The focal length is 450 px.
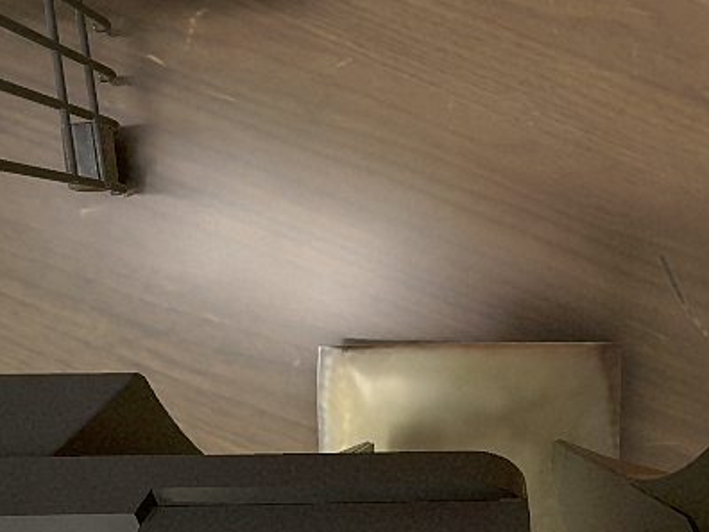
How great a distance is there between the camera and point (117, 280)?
214mm

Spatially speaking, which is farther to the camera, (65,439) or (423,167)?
(423,167)

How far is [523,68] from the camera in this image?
0.17 m

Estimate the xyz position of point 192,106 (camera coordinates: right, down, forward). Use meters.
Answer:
(-0.058, -0.065, 0.204)

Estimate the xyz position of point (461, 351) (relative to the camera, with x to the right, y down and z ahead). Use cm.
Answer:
(4.1, 3.1, 16.4)

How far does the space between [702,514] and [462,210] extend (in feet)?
0.45

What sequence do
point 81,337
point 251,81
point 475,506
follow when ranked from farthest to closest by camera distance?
point 81,337 → point 251,81 → point 475,506

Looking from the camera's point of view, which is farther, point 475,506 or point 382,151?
point 382,151

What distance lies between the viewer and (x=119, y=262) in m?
0.21

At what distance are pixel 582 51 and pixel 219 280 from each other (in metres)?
0.17

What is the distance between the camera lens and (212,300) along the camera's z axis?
0.20 metres

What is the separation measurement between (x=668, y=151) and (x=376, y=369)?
14.4cm

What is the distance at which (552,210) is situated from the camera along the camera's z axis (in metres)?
0.17

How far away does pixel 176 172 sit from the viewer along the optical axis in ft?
0.68

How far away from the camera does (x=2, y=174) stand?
8.81 inches

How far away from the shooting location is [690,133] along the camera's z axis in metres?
0.15

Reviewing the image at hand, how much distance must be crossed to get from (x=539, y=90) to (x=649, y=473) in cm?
14.4
